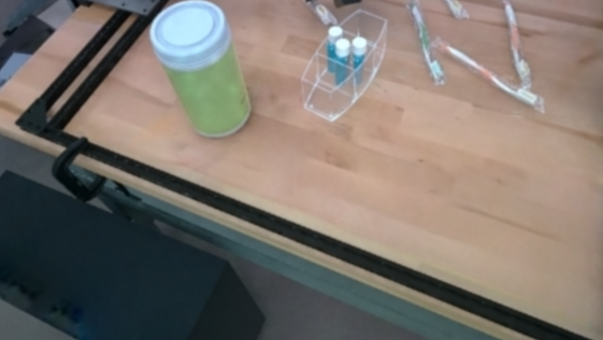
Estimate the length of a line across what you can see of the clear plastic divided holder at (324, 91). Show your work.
Physical span ~ 19.7 cm
Edge pixels: (313, 111), (376, 16)
Span in the image = sqrt((376 - 313)**2 + (111 - 16)**2) = 114 px
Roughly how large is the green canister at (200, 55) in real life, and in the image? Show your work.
Physical span ~ 22.1 cm
Edge pixels: (175, 4), (237, 130)
Span in the image = sqrt((237 - 175)**2 + (130 - 4)**2) = 140 px
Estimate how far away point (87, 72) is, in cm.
88.0
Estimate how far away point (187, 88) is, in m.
0.654
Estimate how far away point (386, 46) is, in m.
0.841
